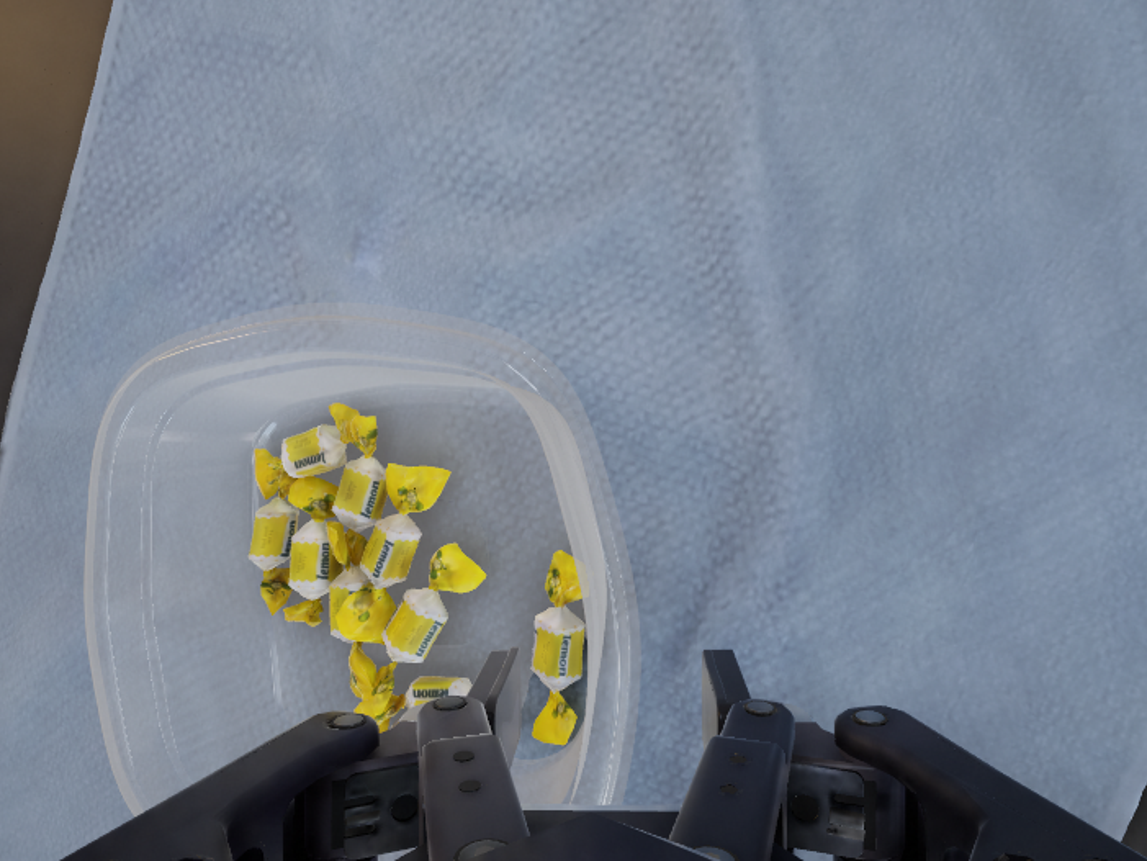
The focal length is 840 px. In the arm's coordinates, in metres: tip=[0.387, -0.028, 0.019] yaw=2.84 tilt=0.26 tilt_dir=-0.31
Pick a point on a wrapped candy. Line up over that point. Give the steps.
Wrapped candy: at (560, 655)
Going straight down, the gripper lands at: (635, 655)
Error right in the image ≈ -0.032 m
Error up in the image ≈ -0.013 m
Image right, in the arm's axes = (cos(yaw), sin(yaw)) = (cos(2.84), sin(2.84)) = (-0.955, 0.297)
Image up, in the arm's axes = (-sin(yaw), cos(yaw)) = (-0.297, -0.955)
Move = error right × image right + error up × image up = -0.032 × (-0.955, 0.297) + (-0.013) × (-0.297, -0.955) = (0.034, 0.003) m
Goal = tip + move = (0.387, -0.028) + (0.034, 0.003) = (0.421, -0.025) m
Length of the move = √(0.034² + 0.003²) = 0.034 m
Lined up already (within 0.02 m)? 0.034 ≥ 0.02, so no
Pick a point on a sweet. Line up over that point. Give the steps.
Sweet: at (311, 449)
Going straight down, the gripper lands at: (635, 655)
Error right in the image ≈ -0.120 m
Error up in the image ≈ 0.050 m
Image right, in the arm's axes = (cos(yaw), sin(yaw)) = (cos(2.84), sin(2.84)) = (-0.955, 0.297)
Image up, in the arm's axes = (-sin(yaw), cos(yaw)) = (-0.297, -0.955)
Move = error right × image right + error up × image up = -0.120 × (-0.955, 0.297) + 0.050 × (-0.297, -0.955) = (0.100, -0.083) m
Goal = tip + move = (0.387, -0.028) + (0.100, -0.083) = (0.487, -0.111) m
Length of the move = √(0.100² + (-0.083)²) = 0.130 m
Lined up already (within 0.02 m)? 0.130 ≥ 0.02, so no
